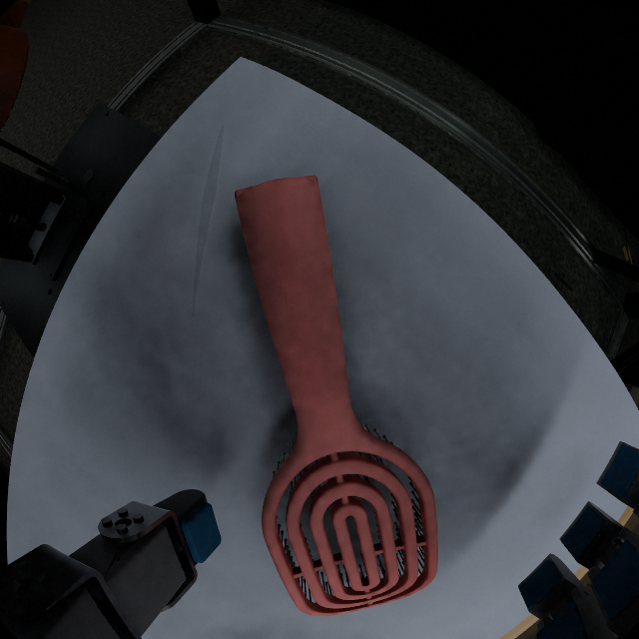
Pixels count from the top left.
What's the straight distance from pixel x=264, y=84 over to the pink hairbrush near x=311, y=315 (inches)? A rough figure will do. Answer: 5 inches.
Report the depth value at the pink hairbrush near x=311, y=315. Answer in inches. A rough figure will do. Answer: 4 inches.
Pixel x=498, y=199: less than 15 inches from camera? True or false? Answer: False.
